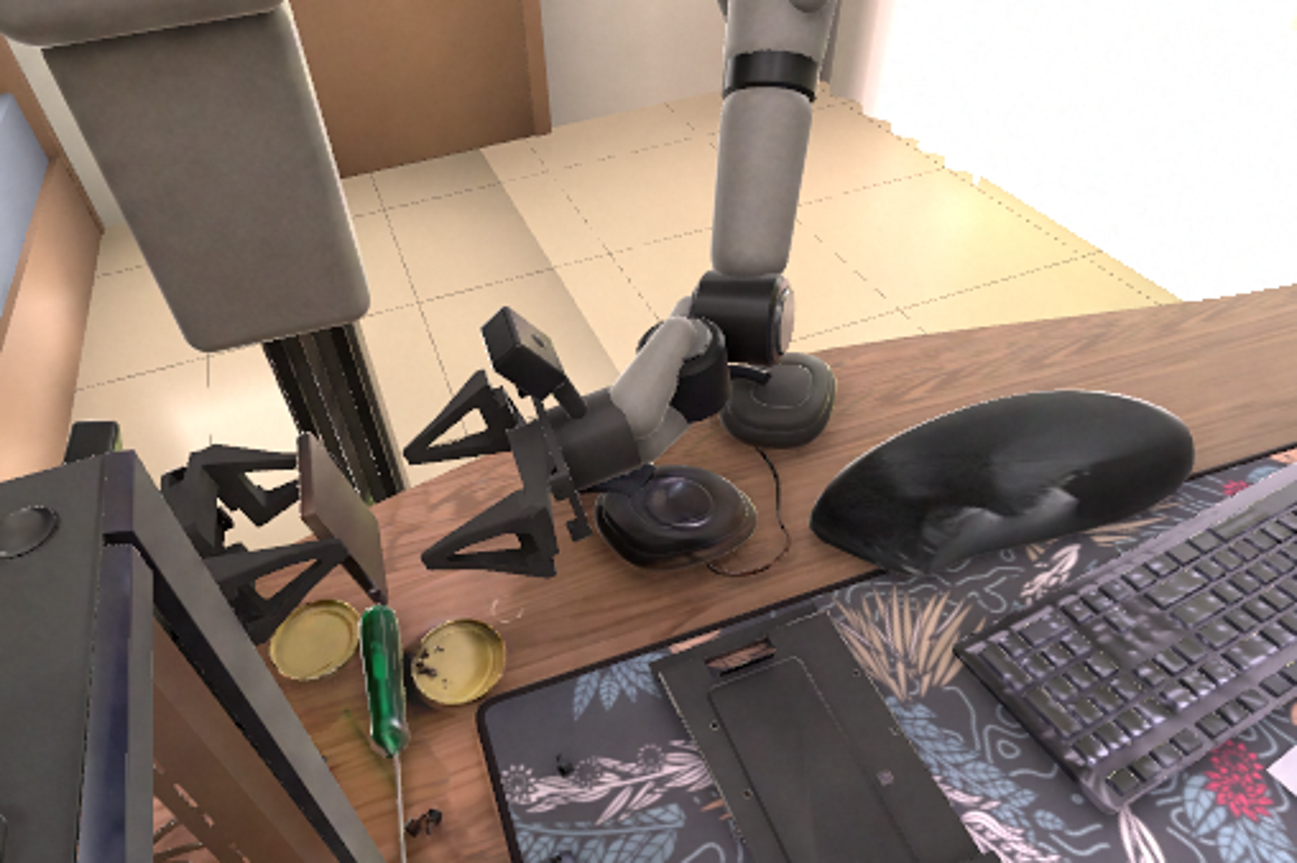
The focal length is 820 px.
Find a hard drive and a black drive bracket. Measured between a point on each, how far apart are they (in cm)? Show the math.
Hard drive: pixel (343, 506), depth ≈ 51.2 cm
Black drive bracket: pixel (823, 726), depth ≈ 53.8 cm
Difference in the image plane ≈ 34.3 cm
Depth difference = 53.8 - 51.2 = 2.6 cm
Straight-line distance = √(difference in the image plane² + depth difference²) = √(34.3² + 2.6²) = 34.4 cm
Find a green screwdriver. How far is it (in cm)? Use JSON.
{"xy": [386, 660], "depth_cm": 59.2}
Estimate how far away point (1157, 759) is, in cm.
50.5
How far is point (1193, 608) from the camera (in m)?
0.579
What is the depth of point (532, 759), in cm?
55.0
